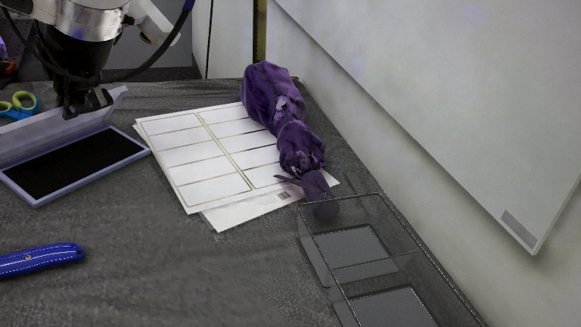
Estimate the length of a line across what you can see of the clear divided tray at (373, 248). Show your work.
Physical size ~ 13.2 cm
Edge pixels: (334, 310), (419, 243)
Size in pixels = sqrt((419 - 334)**2 + (310 - 243)**2) = 108 px
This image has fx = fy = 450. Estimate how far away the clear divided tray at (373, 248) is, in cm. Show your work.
Depth = focal length * physical size / size in pixels = 450 * 13.2 / 108 = 55.0 cm
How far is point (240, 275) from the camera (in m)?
0.540
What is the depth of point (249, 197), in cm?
65.8
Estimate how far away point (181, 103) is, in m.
0.878
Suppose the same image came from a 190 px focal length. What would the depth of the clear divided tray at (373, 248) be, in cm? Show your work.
Depth = focal length * physical size / size in pixels = 190 * 13.2 / 108 = 23.2 cm
